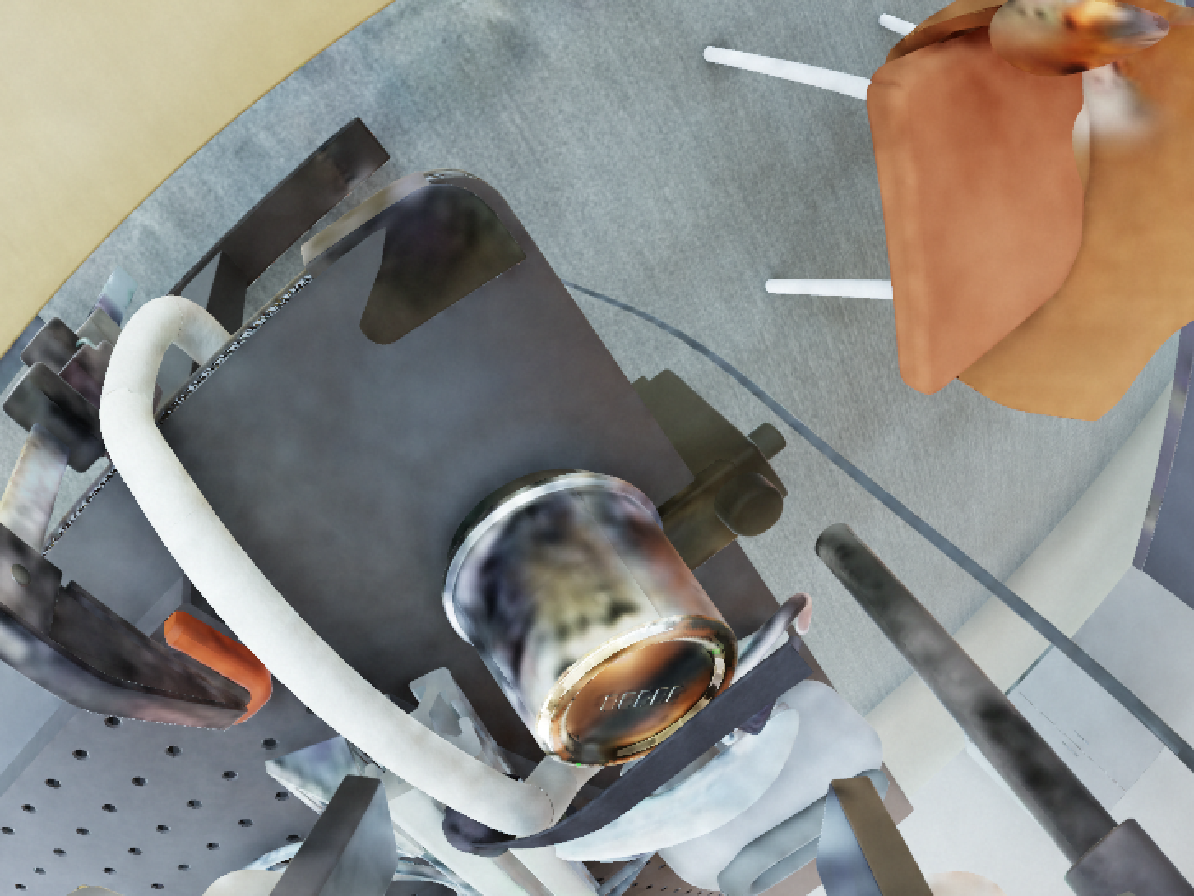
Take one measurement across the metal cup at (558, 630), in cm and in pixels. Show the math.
True size: about 6.1 cm
Endpoints: (495, 677), (673, 547)
Size in pixels = sqrt((673 - 495)^2 + (677 - 547)^2) = 220 px
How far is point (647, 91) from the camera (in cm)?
103.0
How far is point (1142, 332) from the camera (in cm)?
91.9
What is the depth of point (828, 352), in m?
1.487
